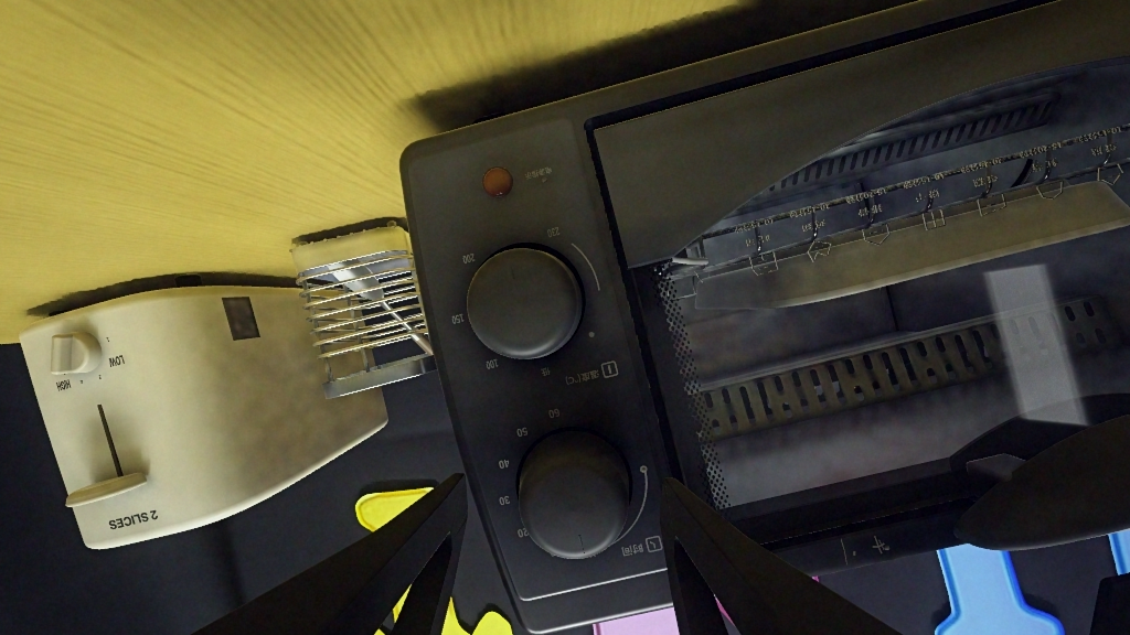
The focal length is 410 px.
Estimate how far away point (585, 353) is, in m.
0.136
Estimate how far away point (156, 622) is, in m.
0.639
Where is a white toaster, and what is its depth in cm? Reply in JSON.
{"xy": [198, 438], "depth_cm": 26.0}
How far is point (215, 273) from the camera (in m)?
0.292
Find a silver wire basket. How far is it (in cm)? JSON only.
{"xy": [385, 245], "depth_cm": 25.9}
